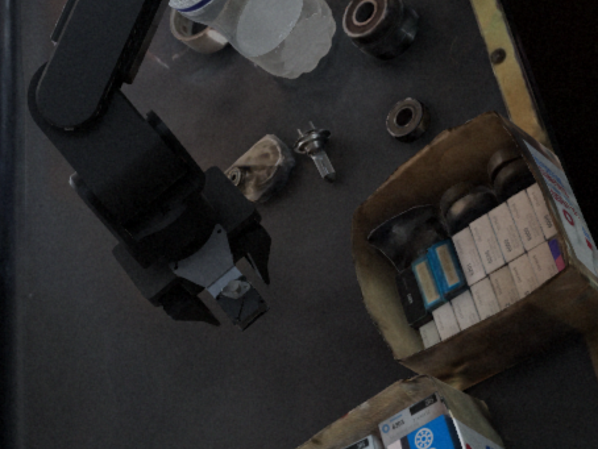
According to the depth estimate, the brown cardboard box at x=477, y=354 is 0.770 m from the camera.
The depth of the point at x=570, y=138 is 1.500 m.
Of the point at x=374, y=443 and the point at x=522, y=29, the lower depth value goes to the point at x=374, y=443.
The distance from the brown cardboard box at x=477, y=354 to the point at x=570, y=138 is 0.787 m.
